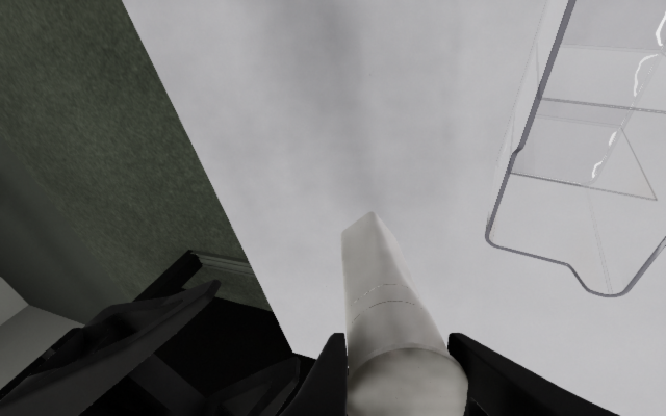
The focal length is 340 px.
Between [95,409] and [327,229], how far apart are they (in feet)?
0.768

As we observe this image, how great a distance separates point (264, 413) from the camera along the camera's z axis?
14.1cm

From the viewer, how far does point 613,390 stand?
0.323m

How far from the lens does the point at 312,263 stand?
0.403 m

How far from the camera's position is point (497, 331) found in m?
0.341

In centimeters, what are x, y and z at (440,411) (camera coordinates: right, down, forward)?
(2.3, 4.4, 7.3)

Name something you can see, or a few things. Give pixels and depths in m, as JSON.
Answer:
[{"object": "white glue stick", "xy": [379, 261], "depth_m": 0.107}]

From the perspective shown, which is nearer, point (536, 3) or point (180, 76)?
point (536, 3)

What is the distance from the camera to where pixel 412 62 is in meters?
0.229

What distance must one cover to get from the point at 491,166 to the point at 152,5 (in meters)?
0.305

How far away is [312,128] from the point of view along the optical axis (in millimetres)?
293

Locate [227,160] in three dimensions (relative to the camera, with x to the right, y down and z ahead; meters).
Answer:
(-0.112, -0.050, 0.361)

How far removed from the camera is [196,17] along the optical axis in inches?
10.90

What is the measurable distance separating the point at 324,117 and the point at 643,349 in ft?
1.076

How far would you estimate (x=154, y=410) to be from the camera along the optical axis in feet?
0.567

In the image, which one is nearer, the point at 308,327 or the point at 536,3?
the point at 536,3

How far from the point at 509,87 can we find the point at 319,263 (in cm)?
26.3

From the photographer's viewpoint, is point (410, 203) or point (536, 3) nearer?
point (536, 3)
